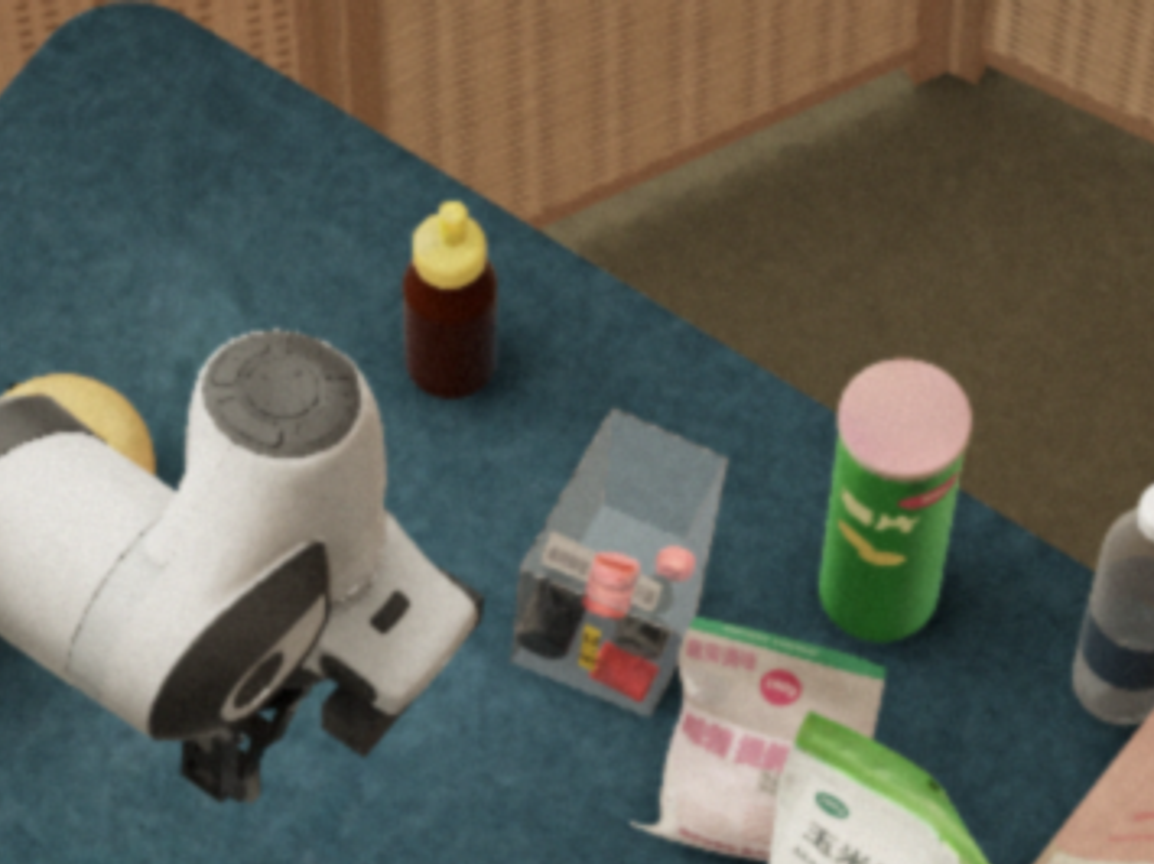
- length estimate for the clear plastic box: 0.15 m
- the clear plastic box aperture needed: 0.10 m
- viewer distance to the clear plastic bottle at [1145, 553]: 2.57 m
